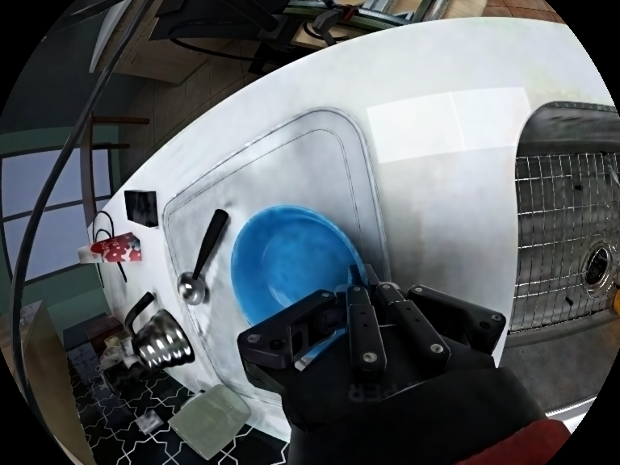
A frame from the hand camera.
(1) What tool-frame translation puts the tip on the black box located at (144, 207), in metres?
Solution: Left by 0.344 meters, then up by 0.033 meters, then forward by 0.169 meters.
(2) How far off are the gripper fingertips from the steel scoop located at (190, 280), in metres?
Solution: About 0.245 meters.
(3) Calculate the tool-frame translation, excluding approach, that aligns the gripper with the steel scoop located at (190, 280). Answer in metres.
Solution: Left by 0.213 meters, then down by 0.066 meters.
